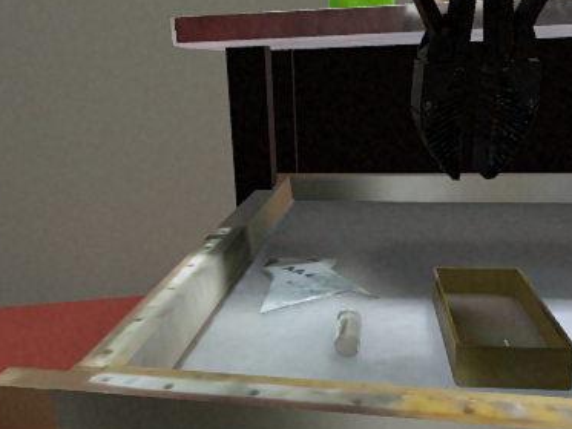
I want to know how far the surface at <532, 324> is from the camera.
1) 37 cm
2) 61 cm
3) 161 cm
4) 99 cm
1
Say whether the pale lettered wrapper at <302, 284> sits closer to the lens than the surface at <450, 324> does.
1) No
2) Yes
1
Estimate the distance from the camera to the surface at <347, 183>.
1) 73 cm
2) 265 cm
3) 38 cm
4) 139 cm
1
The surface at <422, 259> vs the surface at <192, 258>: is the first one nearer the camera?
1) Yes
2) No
2
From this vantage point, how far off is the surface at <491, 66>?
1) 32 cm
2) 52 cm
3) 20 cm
1
